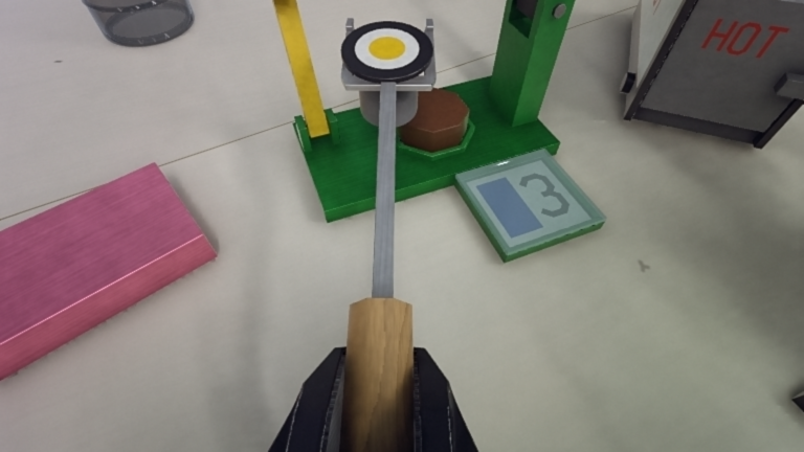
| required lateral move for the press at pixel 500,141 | Right. |
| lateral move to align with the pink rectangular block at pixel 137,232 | Left by 13 centimeters. |
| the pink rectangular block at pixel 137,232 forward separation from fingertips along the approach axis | 9 centimeters. |
